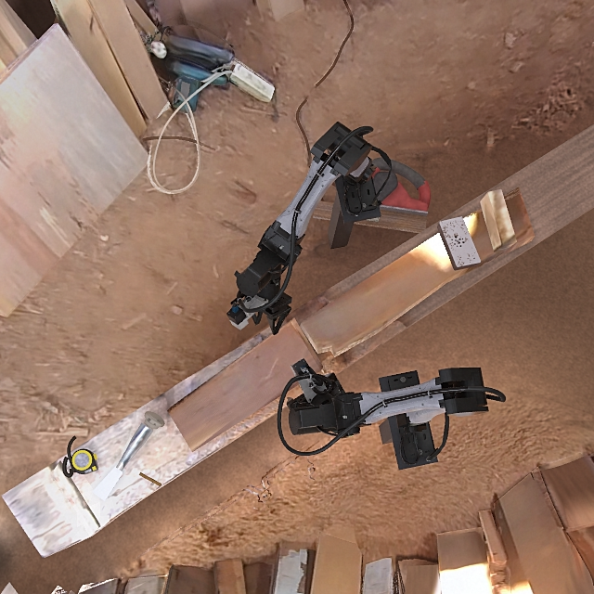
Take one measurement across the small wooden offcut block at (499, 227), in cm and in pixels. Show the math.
Real size ≈ 15.4 cm
Endpoints: (489, 191), (506, 249)
Apparent size = √((506 − 489)² + (249 − 191)²) = 60 px
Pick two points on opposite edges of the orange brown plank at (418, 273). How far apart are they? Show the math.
Real size ≈ 11.7 cm
Endpoints: (407, 253), (431, 294)
Apparent size = √((431 − 407)² + (294 − 253)²) = 48 px
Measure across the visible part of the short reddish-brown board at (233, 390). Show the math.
Real size ≈ 37.0 cm
Endpoints: (177, 426), (309, 343)
Apparent size = √((309 − 177)² + (426 − 343)²) = 156 px
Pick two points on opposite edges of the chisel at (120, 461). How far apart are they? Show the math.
Real size ≈ 23.5 cm
Endpoints: (95, 494), (158, 414)
Apparent size = √((158 − 95)² + (494 − 414)²) = 102 px
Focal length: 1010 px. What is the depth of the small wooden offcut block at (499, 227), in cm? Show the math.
Distance = focal length × real size / apparent size = 1010 × 15.4 / 60 = 259.2 cm
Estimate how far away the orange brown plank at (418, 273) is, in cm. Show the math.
Distance = focal length × real size / apparent size = 1010 × 11.7 / 48 = 246.2 cm
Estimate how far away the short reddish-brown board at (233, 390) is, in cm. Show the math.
Distance = focal length × real size / apparent size = 1010 × 37.0 / 156 = 239.6 cm
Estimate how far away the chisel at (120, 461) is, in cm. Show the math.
Distance = focal length × real size / apparent size = 1010 × 23.5 / 102 = 232.7 cm
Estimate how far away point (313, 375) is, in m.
2.190
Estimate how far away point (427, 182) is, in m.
3.061
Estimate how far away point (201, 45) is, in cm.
309.8
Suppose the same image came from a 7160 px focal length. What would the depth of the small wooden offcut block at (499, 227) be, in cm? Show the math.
Distance = focal length × real size / apparent size = 7160 × 15.4 / 60 = 1837.7 cm
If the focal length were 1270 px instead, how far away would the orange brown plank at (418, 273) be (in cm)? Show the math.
Distance = focal length × real size / apparent size = 1270 × 11.7 / 48 = 309.6 cm
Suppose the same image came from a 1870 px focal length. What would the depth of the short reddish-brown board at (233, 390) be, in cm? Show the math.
Distance = focal length × real size / apparent size = 1870 × 37.0 / 156 = 443.5 cm
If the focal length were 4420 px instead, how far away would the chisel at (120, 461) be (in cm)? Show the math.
Distance = focal length × real size / apparent size = 4420 × 23.5 / 102 = 1018.3 cm
